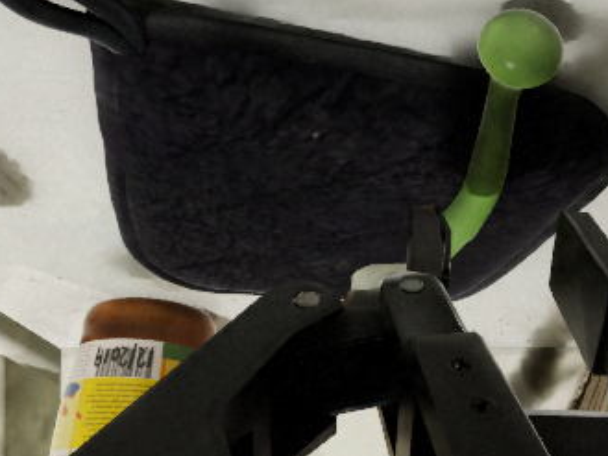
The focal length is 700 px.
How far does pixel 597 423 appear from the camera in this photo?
0.093m

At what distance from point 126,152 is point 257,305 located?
0.116m

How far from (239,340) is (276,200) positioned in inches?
4.55

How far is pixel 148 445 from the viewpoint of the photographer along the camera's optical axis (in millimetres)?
87

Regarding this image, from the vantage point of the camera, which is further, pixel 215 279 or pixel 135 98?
pixel 215 279

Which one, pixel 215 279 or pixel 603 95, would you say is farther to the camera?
pixel 215 279

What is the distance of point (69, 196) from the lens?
26.9 centimetres

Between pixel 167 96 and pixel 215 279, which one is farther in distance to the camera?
pixel 215 279

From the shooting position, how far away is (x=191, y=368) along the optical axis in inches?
3.99

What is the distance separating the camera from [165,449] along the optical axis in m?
0.087

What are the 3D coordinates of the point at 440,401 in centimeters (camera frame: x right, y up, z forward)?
(1.7, -2.2, 8.7)

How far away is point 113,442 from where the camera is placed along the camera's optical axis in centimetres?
8.8

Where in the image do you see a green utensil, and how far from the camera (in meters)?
(512,63), 0.149 meters

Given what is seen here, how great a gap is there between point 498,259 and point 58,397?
1.247 feet

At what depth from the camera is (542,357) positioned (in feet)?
1.334

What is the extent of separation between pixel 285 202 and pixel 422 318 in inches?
4.52

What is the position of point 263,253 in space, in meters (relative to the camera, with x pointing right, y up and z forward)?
(-0.014, -0.009, 0.260)

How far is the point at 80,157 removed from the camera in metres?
0.243
